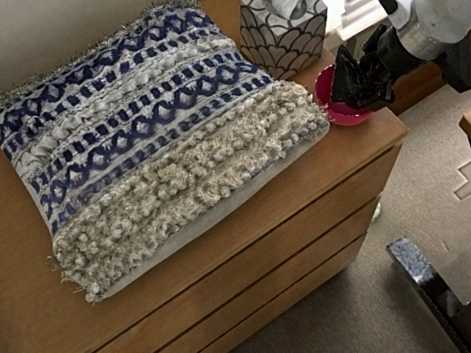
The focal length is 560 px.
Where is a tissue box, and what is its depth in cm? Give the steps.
Pixel: (272, 48)
Opposite edges: (242, 51), (323, 2)
Size in the image = sqrt((323 - 242)**2 + (51 - 2)**2) = 95 px
Actual size ~ 18.1 cm
Depth = focal length * actual size / size in the image = 560 * 18.1 / 95 = 106.7 cm
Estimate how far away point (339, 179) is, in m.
0.98
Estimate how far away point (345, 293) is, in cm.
167.7
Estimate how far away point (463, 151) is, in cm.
186.9
